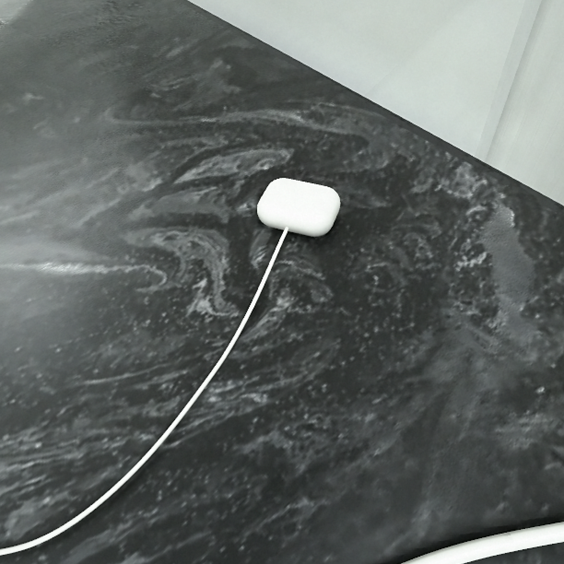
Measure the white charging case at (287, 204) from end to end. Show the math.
Real size: about 5.8 cm
Edges: (260, 198), (336, 215)
Size in the image = sqrt((336 - 260)^2 + (215 - 198)^2) = 78 px
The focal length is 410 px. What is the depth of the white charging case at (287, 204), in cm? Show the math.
Distance = focal length * real size / size in the image = 410 * 5.8 / 78 = 30.5 cm
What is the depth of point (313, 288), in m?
0.287
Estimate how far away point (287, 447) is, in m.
0.226
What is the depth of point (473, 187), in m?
0.341
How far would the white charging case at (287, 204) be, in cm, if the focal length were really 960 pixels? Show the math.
Distance = focal length * real size / size in the image = 960 * 5.8 / 78 = 71.4 cm
